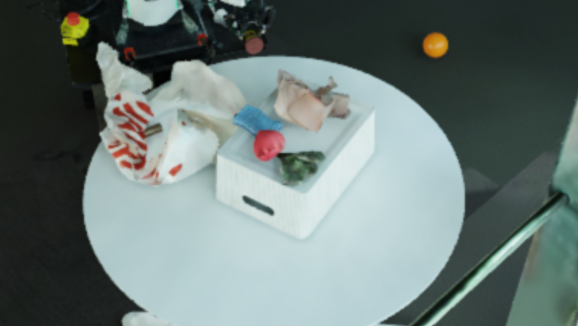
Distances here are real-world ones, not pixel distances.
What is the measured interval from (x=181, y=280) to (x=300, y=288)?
0.29 meters

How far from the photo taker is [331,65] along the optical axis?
2.75 meters

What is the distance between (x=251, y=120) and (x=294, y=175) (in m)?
0.21

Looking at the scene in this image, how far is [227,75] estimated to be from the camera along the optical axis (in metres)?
2.71

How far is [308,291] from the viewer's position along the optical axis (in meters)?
2.19

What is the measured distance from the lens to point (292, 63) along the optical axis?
275.1 centimetres

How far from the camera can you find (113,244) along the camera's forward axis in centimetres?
229.0

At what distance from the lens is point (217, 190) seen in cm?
236.4

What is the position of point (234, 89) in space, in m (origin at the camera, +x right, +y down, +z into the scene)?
(-0.153, -0.207, 2.576)

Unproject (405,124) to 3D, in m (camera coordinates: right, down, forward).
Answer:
(0.328, -0.107, 2.574)

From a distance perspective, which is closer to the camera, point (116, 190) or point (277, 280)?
point (277, 280)

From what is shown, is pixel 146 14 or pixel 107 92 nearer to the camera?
pixel 107 92

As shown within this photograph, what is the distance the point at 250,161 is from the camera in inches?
89.03

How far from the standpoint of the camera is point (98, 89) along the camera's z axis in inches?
141.61

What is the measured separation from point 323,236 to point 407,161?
0.35 metres

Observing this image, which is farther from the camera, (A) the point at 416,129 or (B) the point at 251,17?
(A) the point at 416,129

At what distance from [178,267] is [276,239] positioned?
0.830ft
